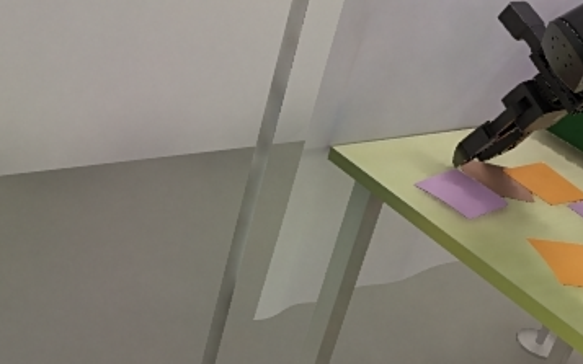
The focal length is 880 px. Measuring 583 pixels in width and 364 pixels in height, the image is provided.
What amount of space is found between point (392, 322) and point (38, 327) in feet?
2.839

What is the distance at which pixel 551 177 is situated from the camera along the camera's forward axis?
132.1 cm

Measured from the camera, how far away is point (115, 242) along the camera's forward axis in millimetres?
2228

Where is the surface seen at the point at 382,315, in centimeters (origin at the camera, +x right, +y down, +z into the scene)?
(23.2, 34.1, 222.9)

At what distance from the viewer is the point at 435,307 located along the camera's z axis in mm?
2322

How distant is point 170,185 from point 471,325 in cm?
93.5

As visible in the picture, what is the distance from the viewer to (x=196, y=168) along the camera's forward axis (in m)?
2.681

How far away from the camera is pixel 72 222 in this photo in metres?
2.259

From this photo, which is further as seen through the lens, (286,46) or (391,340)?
(391,340)

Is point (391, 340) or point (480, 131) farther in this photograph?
point (391, 340)

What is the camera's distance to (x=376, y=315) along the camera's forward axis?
2222 mm

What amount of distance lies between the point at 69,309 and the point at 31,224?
13.69 inches

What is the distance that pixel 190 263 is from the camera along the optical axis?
222.6cm

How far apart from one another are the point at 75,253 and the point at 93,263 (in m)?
0.055

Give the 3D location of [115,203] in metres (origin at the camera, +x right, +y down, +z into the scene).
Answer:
(-0.479, 0.058, 2.393)

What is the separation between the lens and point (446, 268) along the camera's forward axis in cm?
251.8
